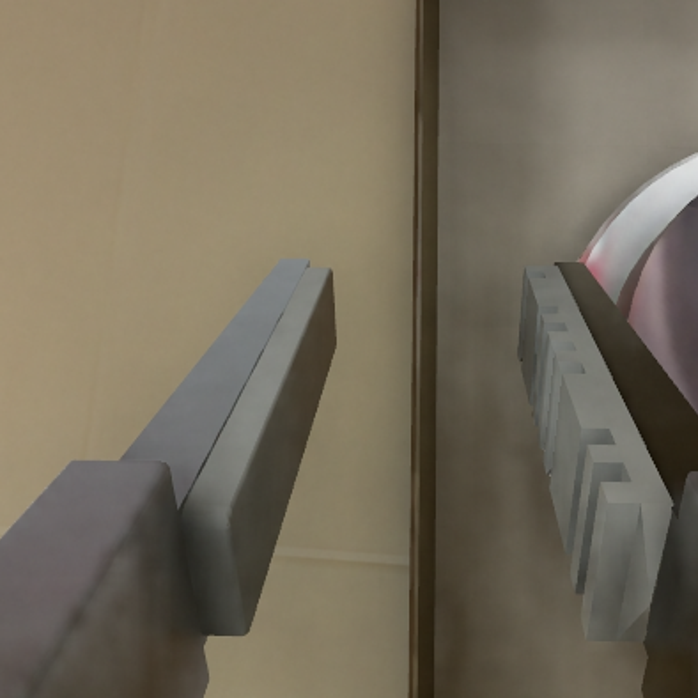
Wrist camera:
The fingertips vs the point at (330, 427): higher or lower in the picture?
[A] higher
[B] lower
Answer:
[A]
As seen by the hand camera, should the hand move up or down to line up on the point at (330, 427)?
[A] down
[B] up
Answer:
[A]
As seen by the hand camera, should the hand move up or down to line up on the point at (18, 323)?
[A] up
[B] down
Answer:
[B]
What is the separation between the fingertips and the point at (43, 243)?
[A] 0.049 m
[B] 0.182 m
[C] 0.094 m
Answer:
[C]
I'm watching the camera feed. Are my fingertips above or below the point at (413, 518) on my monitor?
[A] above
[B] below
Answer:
[A]
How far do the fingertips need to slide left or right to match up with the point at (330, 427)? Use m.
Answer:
Left by 0.020 m
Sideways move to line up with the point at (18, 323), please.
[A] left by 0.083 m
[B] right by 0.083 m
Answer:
[A]
